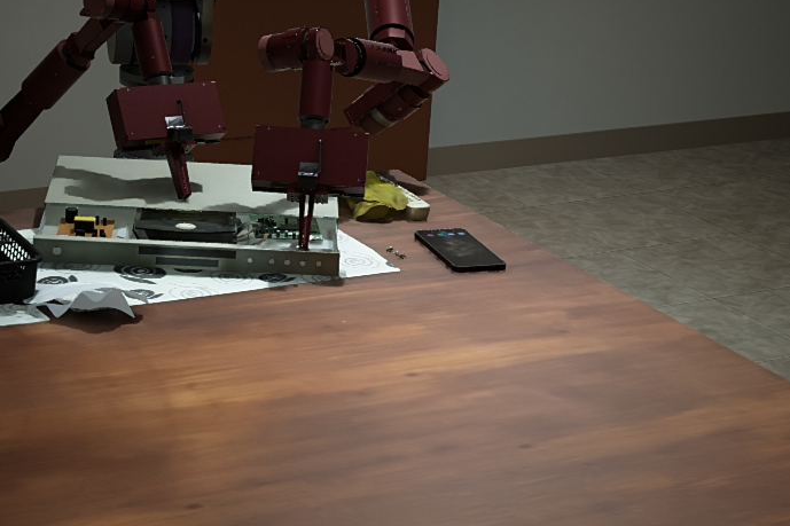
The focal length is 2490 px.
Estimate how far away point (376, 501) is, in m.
2.81
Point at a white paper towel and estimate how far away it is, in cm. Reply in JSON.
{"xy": [114, 292], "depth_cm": 328.3}
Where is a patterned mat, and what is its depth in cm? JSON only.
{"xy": [24, 316], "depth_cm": 328.6}
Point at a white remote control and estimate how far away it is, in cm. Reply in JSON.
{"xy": [419, 205], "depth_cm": 380.8}
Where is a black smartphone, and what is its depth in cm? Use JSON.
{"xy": [458, 251], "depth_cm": 365.3}
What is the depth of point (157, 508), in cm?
275.1
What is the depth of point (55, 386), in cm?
306.8
